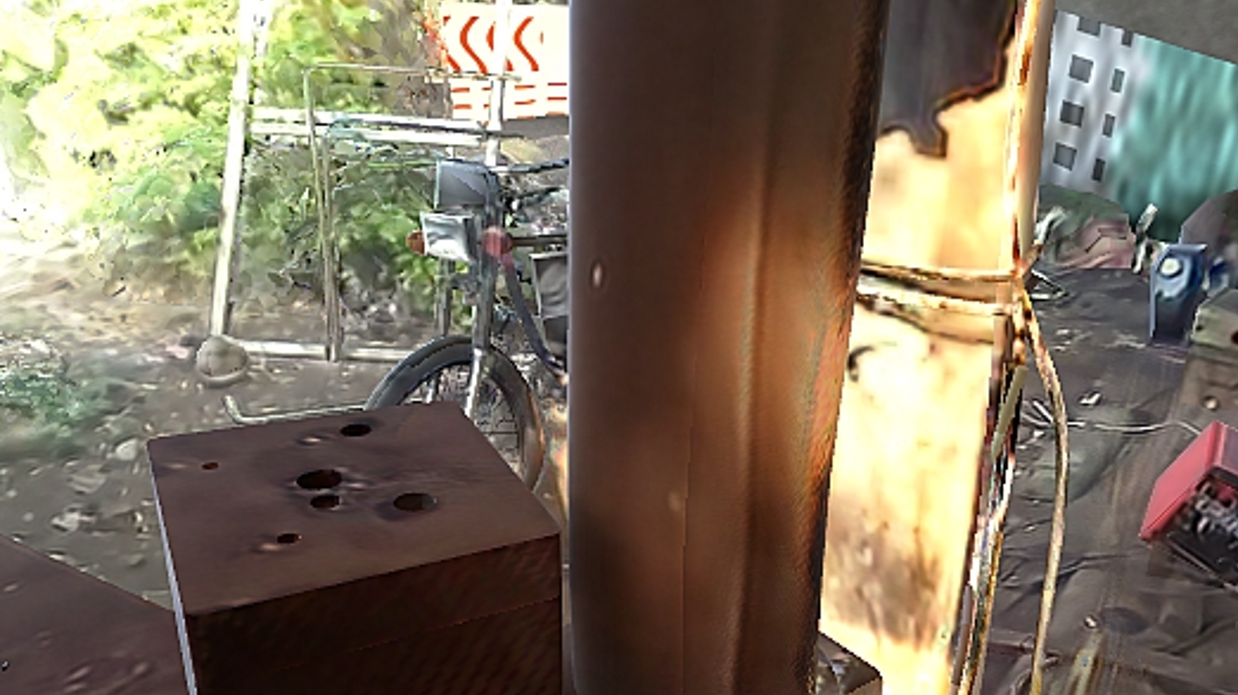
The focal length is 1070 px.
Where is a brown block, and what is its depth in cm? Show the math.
Pixel: (342, 544)
Opposite edges: (185, 670), (561, 605)
Size in pixels = √((561 - 185)² + (670 - 605)²) = 382 px
Real size ≈ 6.5 cm
Distance = focal length × real size / size in pixels = 1070 × 6.5 / 382 = 18.2 cm
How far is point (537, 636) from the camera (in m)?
0.210
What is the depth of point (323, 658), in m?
0.185
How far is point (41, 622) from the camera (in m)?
0.261
